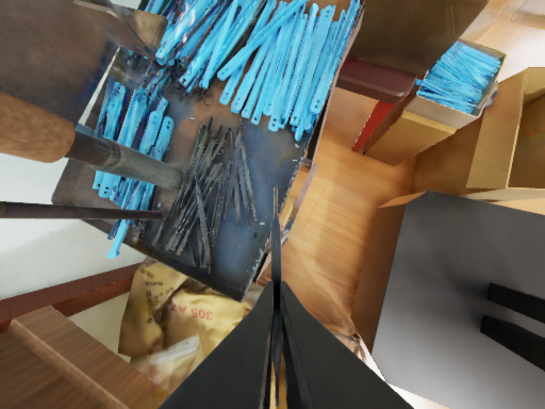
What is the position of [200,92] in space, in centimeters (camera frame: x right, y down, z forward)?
(-9.4, -14.7, 22.7)

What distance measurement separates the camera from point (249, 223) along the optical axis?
19.8cm

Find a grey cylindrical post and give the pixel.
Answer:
(130,162)

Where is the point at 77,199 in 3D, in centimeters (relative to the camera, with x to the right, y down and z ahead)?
(-26.9, -0.7, 23.9)

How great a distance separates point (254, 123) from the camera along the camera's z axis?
8.13 inches

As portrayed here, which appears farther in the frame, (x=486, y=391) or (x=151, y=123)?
(x=486, y=391)

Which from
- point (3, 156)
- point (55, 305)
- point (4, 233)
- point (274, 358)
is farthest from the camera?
point (55, 305)

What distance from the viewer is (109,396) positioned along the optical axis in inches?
8.28

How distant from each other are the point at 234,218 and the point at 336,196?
0.72 meters

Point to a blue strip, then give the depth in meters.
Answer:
(248, 50), 0.206 meters

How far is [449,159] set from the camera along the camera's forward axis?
608 millimetres

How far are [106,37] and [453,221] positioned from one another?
800 mm

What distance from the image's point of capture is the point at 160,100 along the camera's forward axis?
0.710ft

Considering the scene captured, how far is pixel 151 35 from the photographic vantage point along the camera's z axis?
10.2cm

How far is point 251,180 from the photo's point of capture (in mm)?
207

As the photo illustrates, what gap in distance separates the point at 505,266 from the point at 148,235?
2.925 feet

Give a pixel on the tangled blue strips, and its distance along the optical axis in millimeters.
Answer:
[240, 18], 208 millimeters

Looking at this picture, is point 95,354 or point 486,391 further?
point 486,391

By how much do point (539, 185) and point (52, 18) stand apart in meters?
0.94

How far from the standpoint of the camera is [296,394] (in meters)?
0.07
